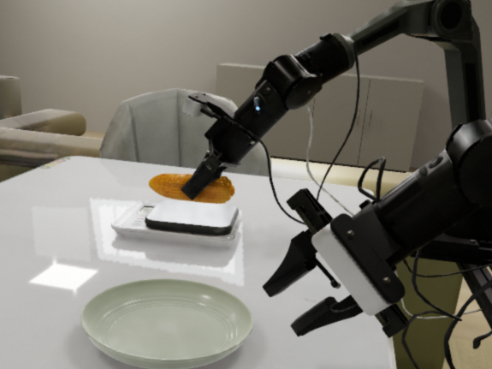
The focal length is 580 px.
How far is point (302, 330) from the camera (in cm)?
55.4
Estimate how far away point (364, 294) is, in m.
0.450
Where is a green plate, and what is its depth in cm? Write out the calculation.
Location: (127, 313)
Edges: (81, 324), (253, 324)
Apparent size = 253 − 81 = 172 px
Real size ≈ 18.6 cm
Depth = focal length × real size / apparent size = 580 × 18.6 / 172 = 62.7 cm
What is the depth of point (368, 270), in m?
0.442
